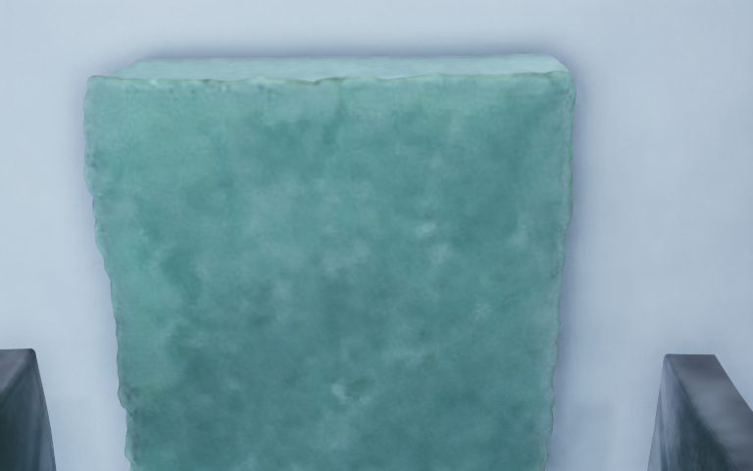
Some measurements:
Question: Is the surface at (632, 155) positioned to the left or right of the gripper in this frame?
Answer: right

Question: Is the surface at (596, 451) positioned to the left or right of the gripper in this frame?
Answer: right

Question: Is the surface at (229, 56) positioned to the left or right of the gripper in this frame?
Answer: left

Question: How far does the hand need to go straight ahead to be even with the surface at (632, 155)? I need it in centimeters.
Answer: 1.4

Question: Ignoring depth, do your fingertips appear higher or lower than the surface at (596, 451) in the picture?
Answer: higher

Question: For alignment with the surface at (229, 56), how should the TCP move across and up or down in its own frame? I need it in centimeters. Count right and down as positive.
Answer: [-1.7, -4.3]

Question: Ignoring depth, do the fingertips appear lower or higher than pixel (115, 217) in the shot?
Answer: lower

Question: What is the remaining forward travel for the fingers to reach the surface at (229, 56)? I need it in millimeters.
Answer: 13

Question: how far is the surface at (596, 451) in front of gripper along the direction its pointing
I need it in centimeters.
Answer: 1.4

